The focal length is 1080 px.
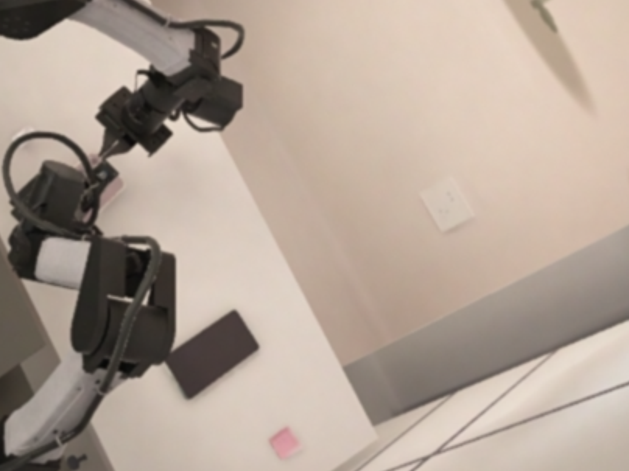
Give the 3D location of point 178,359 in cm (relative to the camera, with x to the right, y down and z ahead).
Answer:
(-20.2, 18.4, 161.1)

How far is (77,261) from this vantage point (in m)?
1.228

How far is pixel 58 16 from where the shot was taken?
1.271 meters

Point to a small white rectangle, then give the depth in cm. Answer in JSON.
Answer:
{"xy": [453, 212], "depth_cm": 202.2}

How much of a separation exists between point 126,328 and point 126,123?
51.7cm

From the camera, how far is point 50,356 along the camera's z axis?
1.582 m

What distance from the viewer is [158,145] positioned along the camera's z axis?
60.58 inches

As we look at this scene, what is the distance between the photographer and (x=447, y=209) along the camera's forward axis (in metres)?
2.028

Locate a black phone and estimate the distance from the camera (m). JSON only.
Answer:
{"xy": [229, 338], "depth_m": 1.683}

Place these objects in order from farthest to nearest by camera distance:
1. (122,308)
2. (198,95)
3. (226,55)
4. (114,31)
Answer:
1. (226,55)
2. (198,95)
3. (114,31)
4. (122,308)

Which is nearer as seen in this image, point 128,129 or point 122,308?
point 122,308

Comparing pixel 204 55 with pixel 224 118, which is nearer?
pixel 204 55

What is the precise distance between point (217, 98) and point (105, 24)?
0.224m

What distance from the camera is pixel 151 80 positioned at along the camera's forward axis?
1.450m

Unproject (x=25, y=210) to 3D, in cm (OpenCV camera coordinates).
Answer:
(-34.9, -3.0, 131.3)

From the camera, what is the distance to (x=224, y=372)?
1654mm

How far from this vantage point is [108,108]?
4.963ft

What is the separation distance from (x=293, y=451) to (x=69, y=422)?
54.7cm

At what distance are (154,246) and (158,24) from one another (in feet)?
1.223
